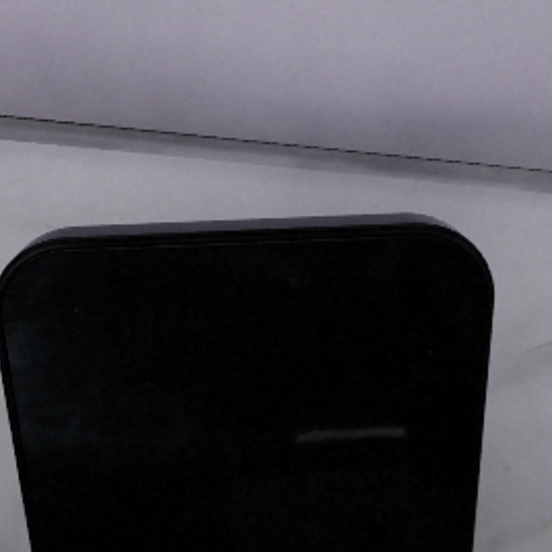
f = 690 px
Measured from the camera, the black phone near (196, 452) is 4.0 inches away.
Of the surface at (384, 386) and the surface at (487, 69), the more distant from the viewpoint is the surface at (487, 69).
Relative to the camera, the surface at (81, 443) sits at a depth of 4.0 inches.
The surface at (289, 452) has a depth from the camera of 4.1 inches.
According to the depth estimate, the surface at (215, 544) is 4.3 inches from the camera.
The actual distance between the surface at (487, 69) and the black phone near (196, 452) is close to 8.9 inches.
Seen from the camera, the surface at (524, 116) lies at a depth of 11.7 inches.
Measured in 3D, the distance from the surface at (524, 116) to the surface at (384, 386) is 9.2 inches.
